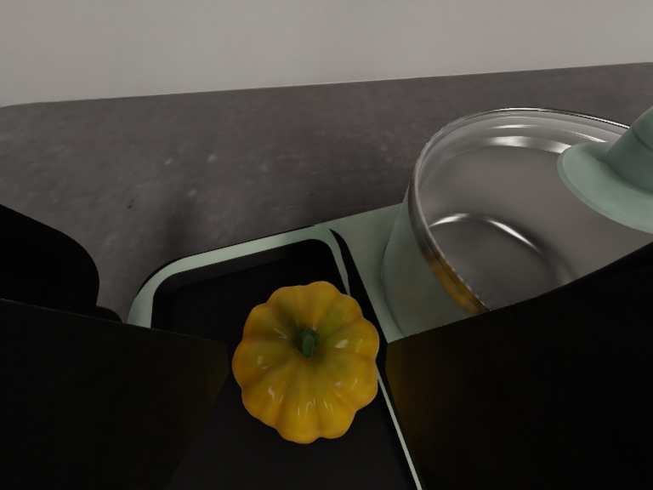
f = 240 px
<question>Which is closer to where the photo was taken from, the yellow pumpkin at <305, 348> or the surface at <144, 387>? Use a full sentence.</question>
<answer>The nearer to the camera, of the yellow pumpkin at <305, 348> and the surface at <144, 387>, is the surface at <144, 387>.</answer>
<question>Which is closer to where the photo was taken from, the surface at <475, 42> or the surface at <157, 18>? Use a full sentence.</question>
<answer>The nearer to the camera, of the surface at <475, 42> and the surface at <157, 18>, is the surface at <157, 18>.</answer>
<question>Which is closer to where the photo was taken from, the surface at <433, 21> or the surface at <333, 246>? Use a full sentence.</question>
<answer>The nearer to the camera, of the surface at <433, 21> and the surface at <333, 246>, is the surface at <333, 246>.</answer>
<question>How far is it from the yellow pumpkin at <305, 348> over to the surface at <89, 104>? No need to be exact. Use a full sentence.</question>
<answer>A string stretched from the yellow pumpkin at <305, 348> to the surface at <89, 104> would measure 0.61 m.</answer>
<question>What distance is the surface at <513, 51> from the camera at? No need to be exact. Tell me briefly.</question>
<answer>The depth of the surface at <513, 51> is 0.45 m.</answer>
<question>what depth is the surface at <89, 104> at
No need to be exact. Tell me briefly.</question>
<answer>The depth of the surface at <89, 104> is 0.43 m.</answer>
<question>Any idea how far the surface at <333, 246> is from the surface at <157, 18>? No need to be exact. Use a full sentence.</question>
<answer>The vector from the surface at <333, 246> to the surface at <157, 18> has a length of 0.46 m.</answer>
